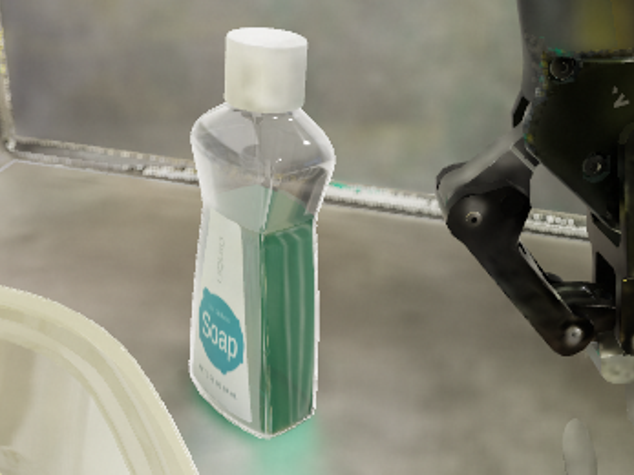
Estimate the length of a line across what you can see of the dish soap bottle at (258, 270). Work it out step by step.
Physical size: about 4.0 cm
Opposite edges: (195, 269), (317, 271)
Apparent size = sqrt((317 - 195)^2 + (271 - 269)^2) = 122 px
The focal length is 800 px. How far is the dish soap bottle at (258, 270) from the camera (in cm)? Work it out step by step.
Distance = focal length * physical size / apparent size = 800 * 4.0 / 122 = 26.2 cm
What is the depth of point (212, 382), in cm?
26.5
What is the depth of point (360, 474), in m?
0.25
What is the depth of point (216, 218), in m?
0.24
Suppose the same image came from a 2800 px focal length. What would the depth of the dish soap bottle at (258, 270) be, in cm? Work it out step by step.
Distance = focal length * physical size / apparent size = 2800 * 4.0 / 122 = 91.8 cm
